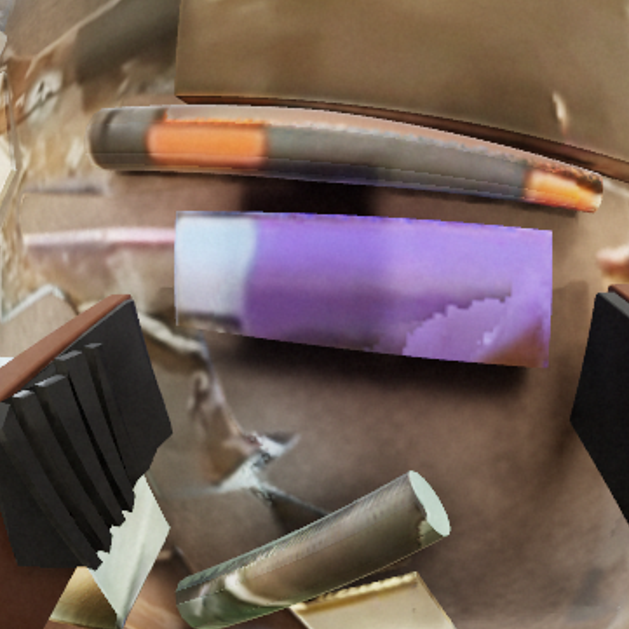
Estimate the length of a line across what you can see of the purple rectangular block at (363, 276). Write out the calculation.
Physical size ~ 2.2 cm
Edge pixels: (357, 349), (368, 216)
Size in the image = sqrt((368 - 357)**2 + (349 - 216)**2) = 133 px
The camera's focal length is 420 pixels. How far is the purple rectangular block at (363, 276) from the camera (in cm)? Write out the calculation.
Depth = focal length * physical size / size in the image = 420 * 2.2 / 133 = 6.9 cm
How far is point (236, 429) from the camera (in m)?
0.085
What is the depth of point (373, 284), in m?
0.069
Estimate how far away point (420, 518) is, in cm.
6.6
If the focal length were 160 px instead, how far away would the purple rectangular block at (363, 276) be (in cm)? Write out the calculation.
Depth = focal length * physical size / size in the image = 160 * 2.2 / 133 = 2.6 cm
